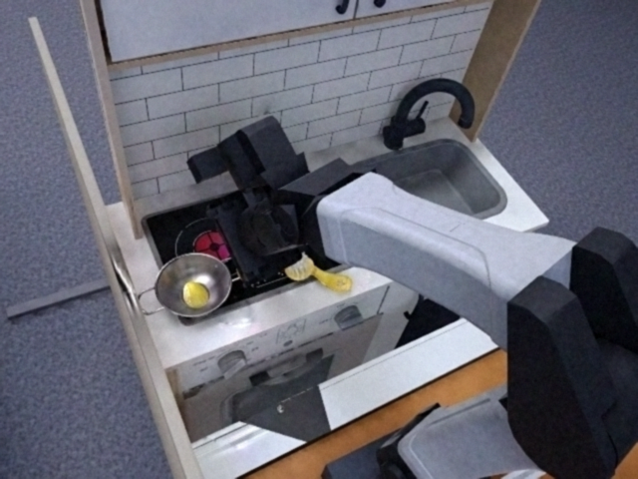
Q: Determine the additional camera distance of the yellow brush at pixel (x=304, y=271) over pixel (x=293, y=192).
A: 326 mm, approximately.
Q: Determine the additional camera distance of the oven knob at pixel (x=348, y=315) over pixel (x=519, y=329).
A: 521 mm, approximately.
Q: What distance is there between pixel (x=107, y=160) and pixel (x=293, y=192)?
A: I get 1424 mm.
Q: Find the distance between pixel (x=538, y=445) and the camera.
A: 345 mm from the camera.
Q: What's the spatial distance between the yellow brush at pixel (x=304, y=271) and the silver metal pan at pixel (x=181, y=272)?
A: Around 165 mm, point to point.
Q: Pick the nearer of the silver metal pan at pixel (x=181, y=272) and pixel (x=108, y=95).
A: Pixel (x=108, y=95), I think.
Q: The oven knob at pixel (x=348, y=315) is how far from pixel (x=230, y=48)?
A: Somewhere around 397 mm.
